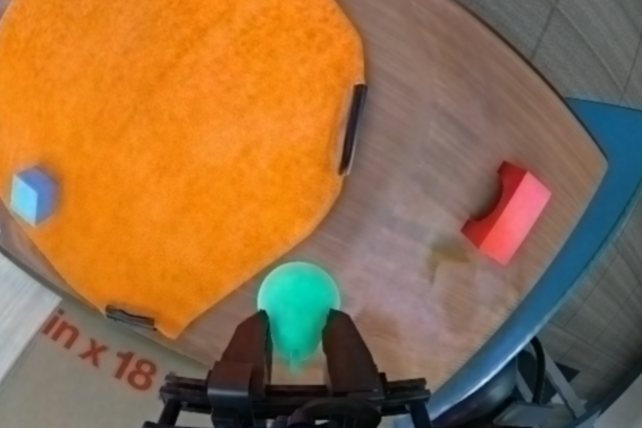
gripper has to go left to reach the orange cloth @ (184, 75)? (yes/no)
Yes
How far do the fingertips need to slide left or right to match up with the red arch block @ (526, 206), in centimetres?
14.1 centimetres to the right
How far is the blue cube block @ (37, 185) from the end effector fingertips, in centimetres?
20.2 centimetres
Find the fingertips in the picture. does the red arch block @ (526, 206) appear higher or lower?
Higher
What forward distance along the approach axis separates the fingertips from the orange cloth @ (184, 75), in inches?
2.5 inches
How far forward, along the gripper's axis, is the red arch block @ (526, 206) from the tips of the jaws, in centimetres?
4.0 centimetres
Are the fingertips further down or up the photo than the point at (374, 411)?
Up
